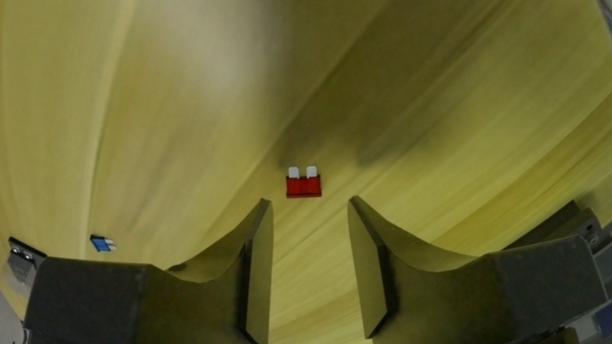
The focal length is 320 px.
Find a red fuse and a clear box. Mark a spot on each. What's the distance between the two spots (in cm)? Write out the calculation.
Red fuse: at (309, 188), depth ≈ 17.2 cm
Clear box: at (20, 284), depth ≈ 22.7 cm
Difference in the image plane ≈ 31.2 cm
Depth difference = 22.7 - 17.2 = 5.5 cm
Straight-line distance = sqrt(difference in the image plane^2 + depth difference^2) = sqrt(31.2^2 + 5.5^2) = 31.7 cm
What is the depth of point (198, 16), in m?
0.112
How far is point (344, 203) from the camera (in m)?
0.186
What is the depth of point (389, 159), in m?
0.163
